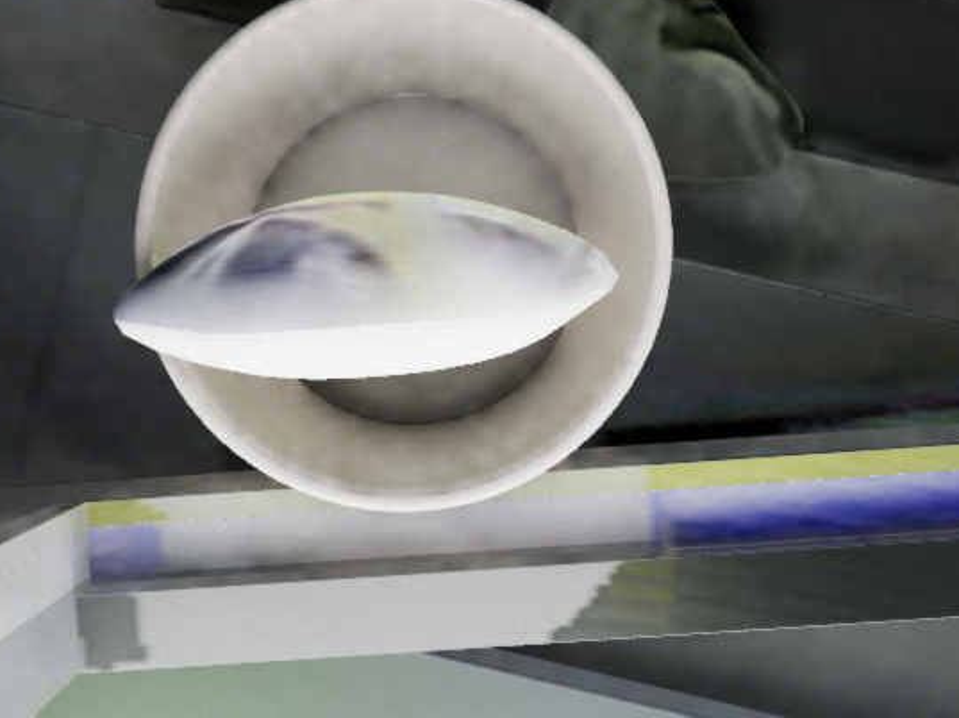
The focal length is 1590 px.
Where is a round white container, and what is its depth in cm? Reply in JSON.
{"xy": [409, 213], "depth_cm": 39.1}
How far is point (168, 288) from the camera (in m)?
0.378
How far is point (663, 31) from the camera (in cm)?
56.6
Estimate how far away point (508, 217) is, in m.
0.400
